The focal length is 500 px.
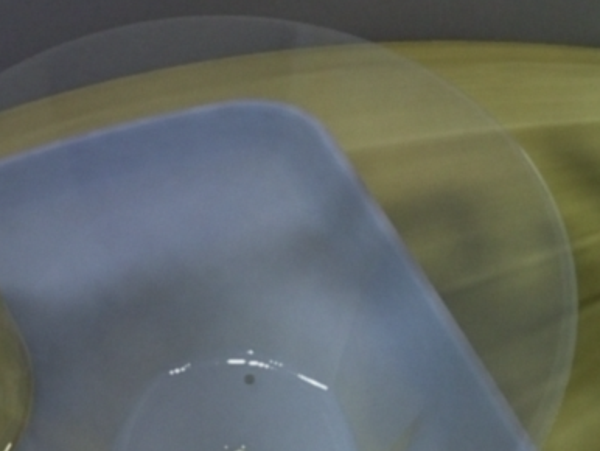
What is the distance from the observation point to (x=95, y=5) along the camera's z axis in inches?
8.33

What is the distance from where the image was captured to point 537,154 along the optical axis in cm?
21.7

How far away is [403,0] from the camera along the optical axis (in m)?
0.27

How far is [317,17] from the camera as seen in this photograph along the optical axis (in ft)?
0.86

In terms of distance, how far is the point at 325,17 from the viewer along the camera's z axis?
10.35 inches

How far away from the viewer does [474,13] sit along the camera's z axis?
0.29 m

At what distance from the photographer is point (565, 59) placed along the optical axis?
12.16 inches

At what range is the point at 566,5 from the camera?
30.2cm

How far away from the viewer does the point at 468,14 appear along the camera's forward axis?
289 millimetres
